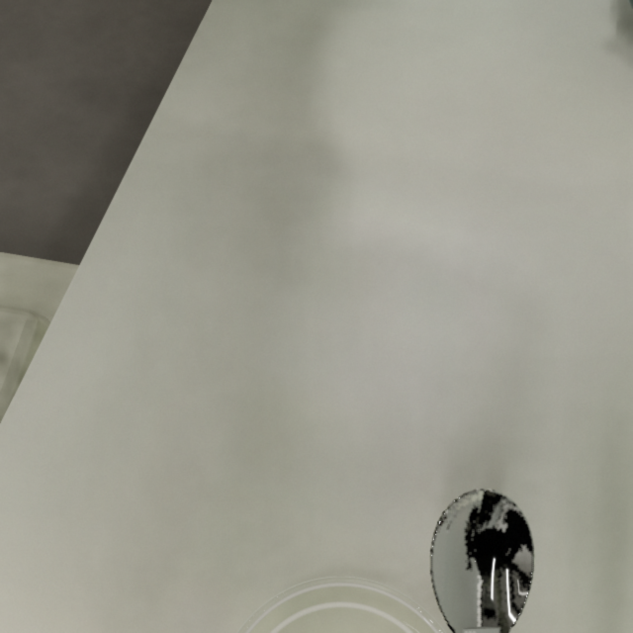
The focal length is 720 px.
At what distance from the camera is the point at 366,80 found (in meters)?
0.421

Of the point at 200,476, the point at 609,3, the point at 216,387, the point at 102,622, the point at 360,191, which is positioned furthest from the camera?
the point at 609,3

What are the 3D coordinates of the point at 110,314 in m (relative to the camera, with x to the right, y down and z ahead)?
(-0.092, -0.001, 0.322)

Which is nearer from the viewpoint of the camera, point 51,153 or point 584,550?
point 584,550

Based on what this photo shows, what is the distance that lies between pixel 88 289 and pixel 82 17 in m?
1.347

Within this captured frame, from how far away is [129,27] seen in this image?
58.19 inches

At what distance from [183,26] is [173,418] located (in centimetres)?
138.3

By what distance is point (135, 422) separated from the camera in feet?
0.980

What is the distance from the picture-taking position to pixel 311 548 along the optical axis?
0.284 m

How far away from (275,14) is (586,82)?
0.197 m

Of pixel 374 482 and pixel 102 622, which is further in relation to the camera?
pixel 374 482

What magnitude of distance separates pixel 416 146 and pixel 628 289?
13.6 cm

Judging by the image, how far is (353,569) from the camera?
28.2 cm

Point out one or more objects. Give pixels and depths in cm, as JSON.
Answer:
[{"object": "spoon", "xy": [466, 564], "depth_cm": 18.7}]

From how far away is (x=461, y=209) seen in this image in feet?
1.256

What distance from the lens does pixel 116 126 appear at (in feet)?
4.403

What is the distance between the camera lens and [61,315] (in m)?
0.318

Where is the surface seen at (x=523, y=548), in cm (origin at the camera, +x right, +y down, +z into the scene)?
(5.3, 5.9, 18.4)
